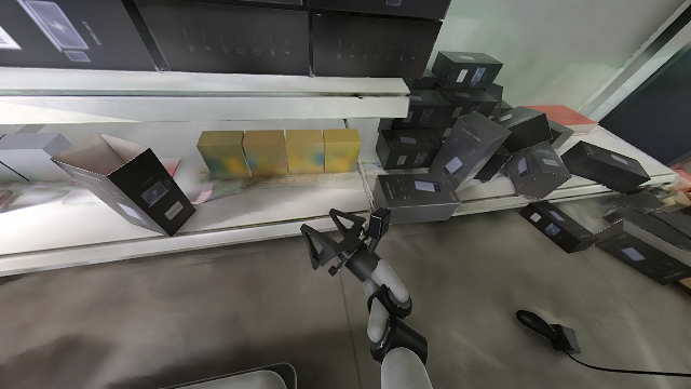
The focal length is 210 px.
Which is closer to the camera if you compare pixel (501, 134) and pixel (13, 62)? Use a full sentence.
Weighing pixel (501, 134) against pixel (13, 62) for camera distance, the nearer is pixel (13, 62).

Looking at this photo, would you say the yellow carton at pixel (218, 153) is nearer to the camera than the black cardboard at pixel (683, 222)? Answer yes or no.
yes

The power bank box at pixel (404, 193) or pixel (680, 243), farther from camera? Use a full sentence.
Checking the power bank box at pixel (404, 193) against pixel (680, 243), the farther from the camera turns out to be pixel (680, 243).

